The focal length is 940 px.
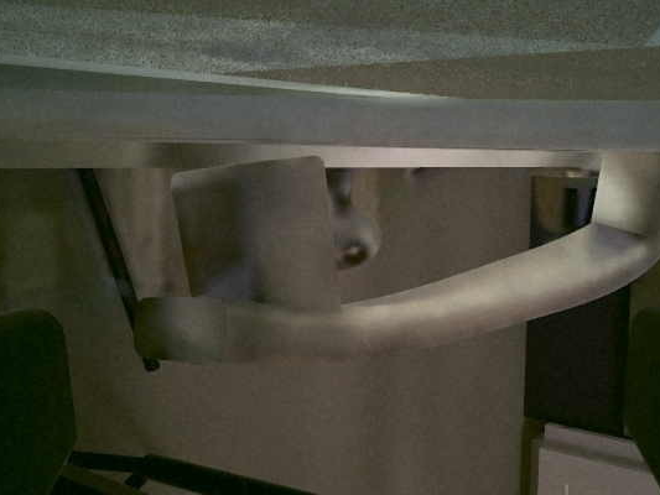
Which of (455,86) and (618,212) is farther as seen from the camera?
(455,86)

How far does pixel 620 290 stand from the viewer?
1.688 meters

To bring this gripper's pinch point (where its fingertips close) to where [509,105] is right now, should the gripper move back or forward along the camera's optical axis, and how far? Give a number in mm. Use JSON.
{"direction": "back", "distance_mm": 62}

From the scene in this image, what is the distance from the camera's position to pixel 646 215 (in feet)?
0.539

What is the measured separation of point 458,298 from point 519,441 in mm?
1809

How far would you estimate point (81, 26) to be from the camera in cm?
11.8

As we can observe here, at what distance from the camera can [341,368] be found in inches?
55.62

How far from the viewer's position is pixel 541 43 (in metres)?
0.127

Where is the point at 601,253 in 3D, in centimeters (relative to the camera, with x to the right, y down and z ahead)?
(4.3, 0.1, 14.9)

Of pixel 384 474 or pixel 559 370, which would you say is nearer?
pixel 384 474

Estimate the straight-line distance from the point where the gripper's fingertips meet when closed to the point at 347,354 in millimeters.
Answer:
7

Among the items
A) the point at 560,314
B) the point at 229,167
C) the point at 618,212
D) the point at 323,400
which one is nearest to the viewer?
the point at 229,167

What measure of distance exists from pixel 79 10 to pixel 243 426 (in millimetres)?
1198

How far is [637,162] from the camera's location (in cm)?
16.8

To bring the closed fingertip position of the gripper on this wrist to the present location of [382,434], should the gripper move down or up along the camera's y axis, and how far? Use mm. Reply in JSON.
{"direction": "down", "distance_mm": 287}

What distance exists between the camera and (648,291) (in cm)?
163.4

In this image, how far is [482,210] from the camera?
1.673 m

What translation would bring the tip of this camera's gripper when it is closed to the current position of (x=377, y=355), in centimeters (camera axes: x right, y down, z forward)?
(0.3, -0.2, 1.1)

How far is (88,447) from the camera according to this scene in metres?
1.085

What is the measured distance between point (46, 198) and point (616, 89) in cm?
88.9

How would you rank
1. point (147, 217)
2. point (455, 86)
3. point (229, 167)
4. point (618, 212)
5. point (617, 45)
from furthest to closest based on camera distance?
point (147, 217) → point (455, 86) → point (618, 212) → point (617, 45) → point (229, 167)

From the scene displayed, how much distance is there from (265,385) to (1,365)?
1239mm

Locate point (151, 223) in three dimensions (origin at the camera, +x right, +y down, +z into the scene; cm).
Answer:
(-21.2, -2.9, 112.8)

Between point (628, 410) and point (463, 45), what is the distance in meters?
0.064

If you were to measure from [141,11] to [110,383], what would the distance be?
1.041 meters

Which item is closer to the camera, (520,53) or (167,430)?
(520,53)

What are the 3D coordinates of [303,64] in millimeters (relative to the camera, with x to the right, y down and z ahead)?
(-5, -32, 165)
